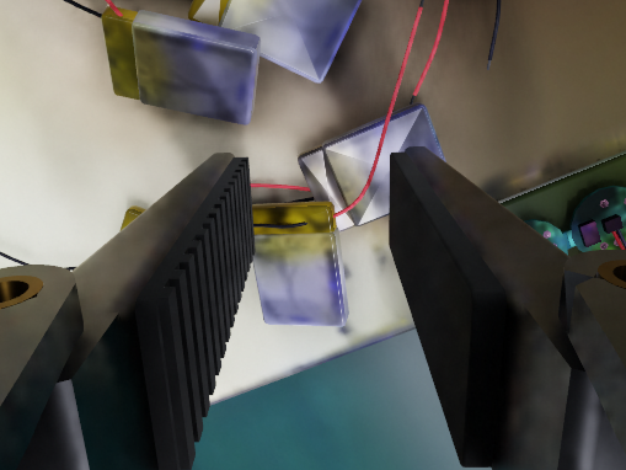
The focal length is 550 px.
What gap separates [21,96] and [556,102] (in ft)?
0.376

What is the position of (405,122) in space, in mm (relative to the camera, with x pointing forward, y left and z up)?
(113, -19, 23)

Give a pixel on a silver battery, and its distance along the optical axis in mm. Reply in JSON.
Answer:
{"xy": [289, 268], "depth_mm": 121}

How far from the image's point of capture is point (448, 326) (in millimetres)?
61

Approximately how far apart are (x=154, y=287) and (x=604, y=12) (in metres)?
0.106

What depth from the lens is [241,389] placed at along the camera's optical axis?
14.2 centimetres

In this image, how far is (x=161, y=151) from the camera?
12.1 cm

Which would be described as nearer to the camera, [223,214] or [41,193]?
[223,214]

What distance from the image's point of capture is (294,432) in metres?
0.198

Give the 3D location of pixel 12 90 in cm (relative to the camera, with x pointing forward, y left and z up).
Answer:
(11.6, 6.4, 3.1)

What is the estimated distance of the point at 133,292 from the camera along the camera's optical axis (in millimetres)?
52

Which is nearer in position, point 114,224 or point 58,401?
point 58,401

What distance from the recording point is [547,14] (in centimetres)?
11.0

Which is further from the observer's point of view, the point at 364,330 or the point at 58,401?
the point at 364,330

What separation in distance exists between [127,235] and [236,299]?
0.029 m

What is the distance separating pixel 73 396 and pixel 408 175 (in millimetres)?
65

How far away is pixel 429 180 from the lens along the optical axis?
0.086m

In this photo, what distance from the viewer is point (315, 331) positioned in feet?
0.446
